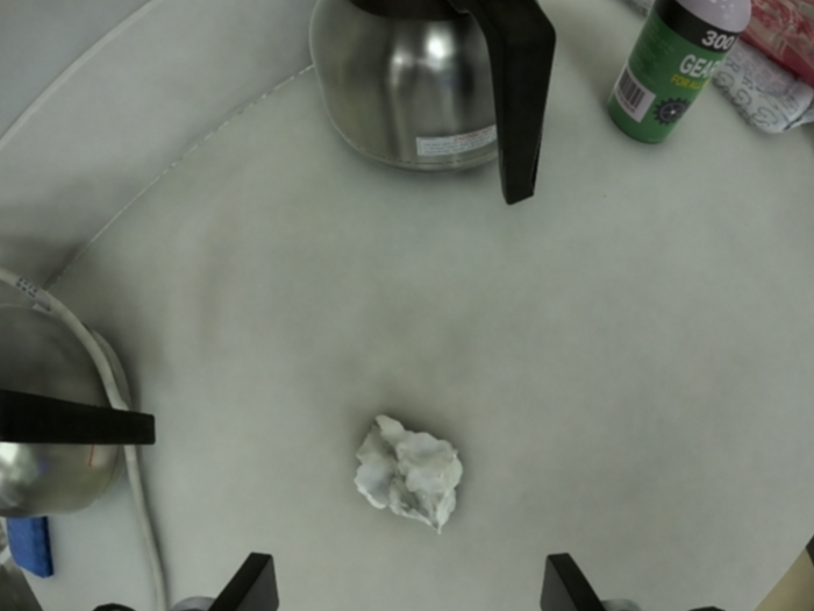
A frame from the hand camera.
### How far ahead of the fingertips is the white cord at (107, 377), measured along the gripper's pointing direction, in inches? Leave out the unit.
4.5

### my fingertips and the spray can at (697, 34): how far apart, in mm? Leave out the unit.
328

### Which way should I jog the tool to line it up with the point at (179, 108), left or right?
left

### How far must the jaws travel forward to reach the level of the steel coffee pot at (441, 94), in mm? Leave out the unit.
88

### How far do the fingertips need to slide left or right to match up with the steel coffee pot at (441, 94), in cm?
1.7 to the right

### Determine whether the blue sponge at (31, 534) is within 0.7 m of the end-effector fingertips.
Yep

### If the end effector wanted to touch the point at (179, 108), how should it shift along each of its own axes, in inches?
7.6 to the left, 10.6 up, 6.1 forward

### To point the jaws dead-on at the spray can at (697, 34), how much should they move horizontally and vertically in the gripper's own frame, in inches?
7.1 to the right, 10.6 up

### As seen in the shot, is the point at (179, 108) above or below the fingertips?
Above

